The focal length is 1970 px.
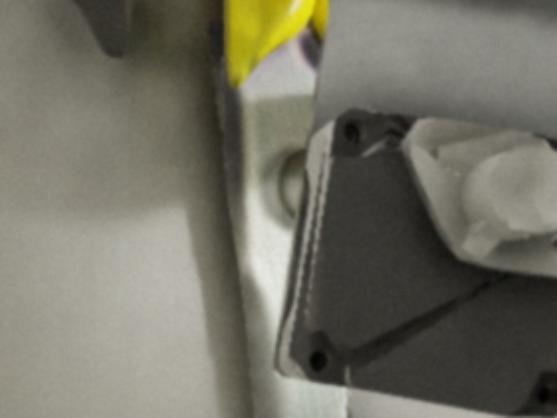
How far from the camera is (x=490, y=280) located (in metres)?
0.176

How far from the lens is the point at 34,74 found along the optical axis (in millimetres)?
314

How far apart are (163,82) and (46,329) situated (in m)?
0.045

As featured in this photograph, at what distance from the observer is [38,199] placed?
30.9 centimetres

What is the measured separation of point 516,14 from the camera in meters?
0.199

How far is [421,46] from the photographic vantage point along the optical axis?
0.647ft

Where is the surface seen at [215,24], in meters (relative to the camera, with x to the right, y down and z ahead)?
(-0.010, -0.029, 0.315)

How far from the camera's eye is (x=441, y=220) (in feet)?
0.568

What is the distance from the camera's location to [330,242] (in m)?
0.175

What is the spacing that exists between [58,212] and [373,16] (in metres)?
0.122

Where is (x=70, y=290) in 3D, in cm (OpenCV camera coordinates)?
(-3.2, 1.3, 30.7)

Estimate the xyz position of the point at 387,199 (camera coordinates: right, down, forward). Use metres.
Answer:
(0.010, -0.001, 0.176)

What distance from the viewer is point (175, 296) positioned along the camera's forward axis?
0.309 meters

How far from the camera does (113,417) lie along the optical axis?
0.303 meters

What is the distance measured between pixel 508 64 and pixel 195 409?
0.122 metres
